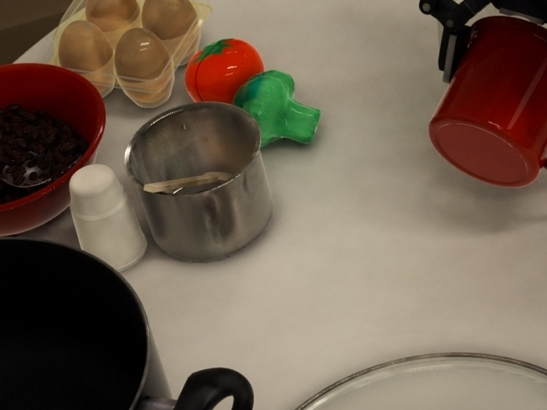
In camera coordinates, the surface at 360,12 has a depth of 1.70 m.
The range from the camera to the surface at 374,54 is 1.66 m.
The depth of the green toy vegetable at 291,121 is 1.58 m.
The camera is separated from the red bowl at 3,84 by 1.64 m.
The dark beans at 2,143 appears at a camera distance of 1.63 m.
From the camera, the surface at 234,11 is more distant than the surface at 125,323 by 0.31 m.
